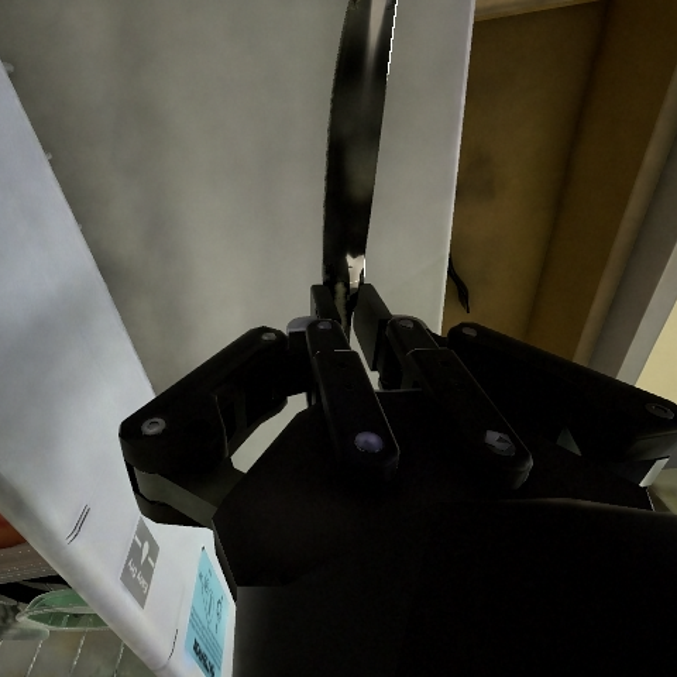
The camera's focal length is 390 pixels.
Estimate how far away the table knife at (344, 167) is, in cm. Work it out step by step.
Actual span ≈ 1.8 cm
Endpoints: (326, 165), (376, 171)
Span in pixels = √((376 − 326)² + (171 − 165)²) = 50 px
Distance = focal length × actual span / span in pixels = 390 × 1.8 / 50 = 14.0 cm
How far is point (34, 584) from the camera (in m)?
0.431
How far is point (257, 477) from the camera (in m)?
0.078
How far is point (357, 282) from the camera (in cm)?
16.3
